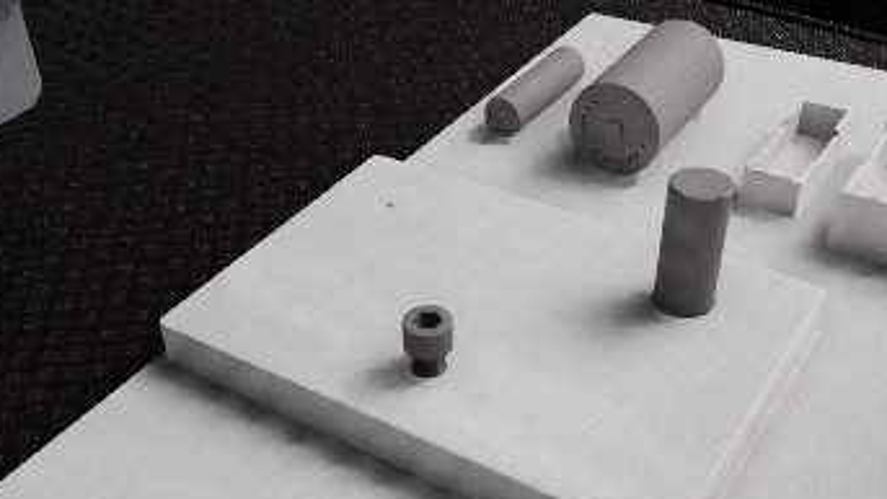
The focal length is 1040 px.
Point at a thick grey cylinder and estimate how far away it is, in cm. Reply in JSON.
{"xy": [660, 76], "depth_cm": 34.3}
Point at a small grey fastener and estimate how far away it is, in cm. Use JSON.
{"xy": [430, 321], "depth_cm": 26.0}
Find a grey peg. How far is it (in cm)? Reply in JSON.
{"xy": [704, 195], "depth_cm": 25.2}
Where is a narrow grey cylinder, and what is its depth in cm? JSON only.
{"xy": [552, 78], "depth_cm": 38.4}
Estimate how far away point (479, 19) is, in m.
0.478
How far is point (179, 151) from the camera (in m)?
0.400
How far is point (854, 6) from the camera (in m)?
0.520
